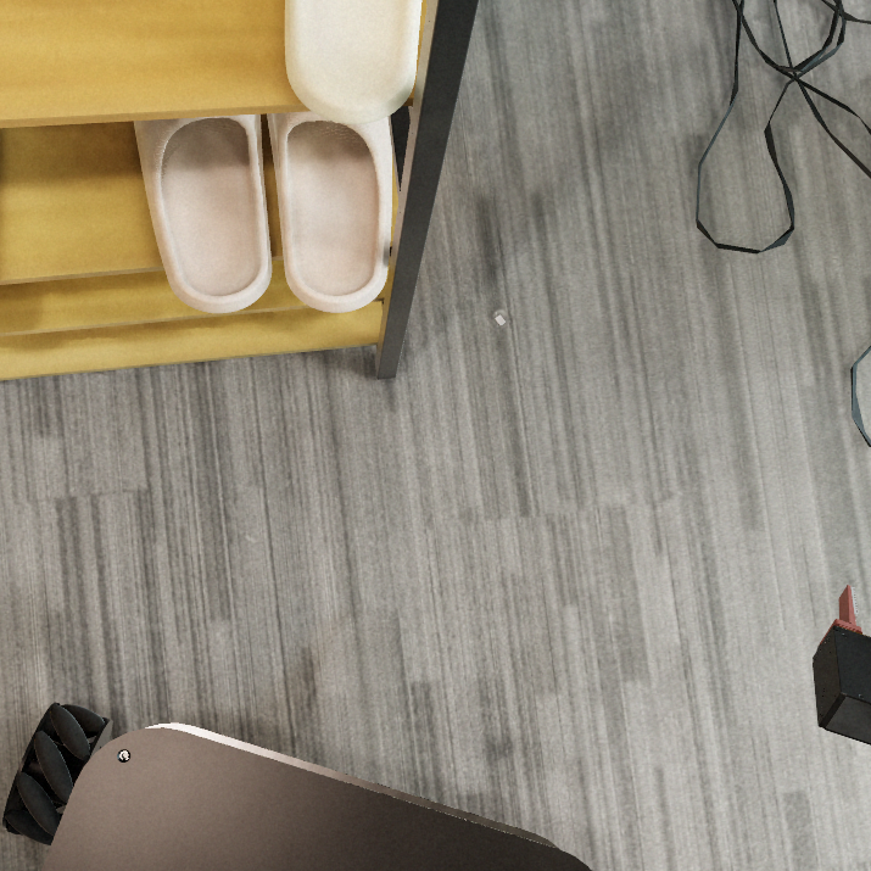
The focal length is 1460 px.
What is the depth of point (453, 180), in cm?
191.8
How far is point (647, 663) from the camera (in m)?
1.87
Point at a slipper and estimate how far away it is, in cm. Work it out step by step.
Location: (229, 249)
Endpoints: (151, 219), (266, 210)
Size in the image = sqrt((266 - 151)**2 + (219 - 210)**2) = 115 px
True size ~ 10.4 cm
Distance = focal length * true size / size in the image = 1460 * 10.4 / 115 = 132.0 cm
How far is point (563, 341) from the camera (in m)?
1.91
